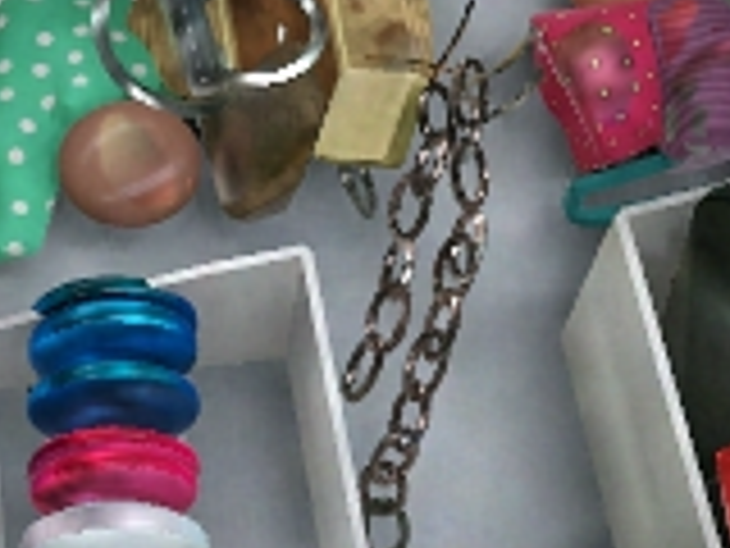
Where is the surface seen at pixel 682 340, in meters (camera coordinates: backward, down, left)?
(-0.262, 0.010, -0.046)

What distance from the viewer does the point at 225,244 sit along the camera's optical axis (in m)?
0.291

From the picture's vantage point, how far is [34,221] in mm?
281

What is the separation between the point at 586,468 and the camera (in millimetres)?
278

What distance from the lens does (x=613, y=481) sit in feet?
0.885

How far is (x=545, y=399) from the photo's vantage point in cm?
28.3

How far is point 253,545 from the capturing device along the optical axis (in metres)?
0.266

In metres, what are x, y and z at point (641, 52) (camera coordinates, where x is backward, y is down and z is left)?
(-0.294, -0.036, -0.044)

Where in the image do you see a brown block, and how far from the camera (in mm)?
[257,93], 289 mm

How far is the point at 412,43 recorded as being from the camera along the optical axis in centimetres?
29.7

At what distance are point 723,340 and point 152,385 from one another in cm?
8.1

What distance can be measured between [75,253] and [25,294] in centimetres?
1.1

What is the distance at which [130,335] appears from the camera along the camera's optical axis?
0.826 ft
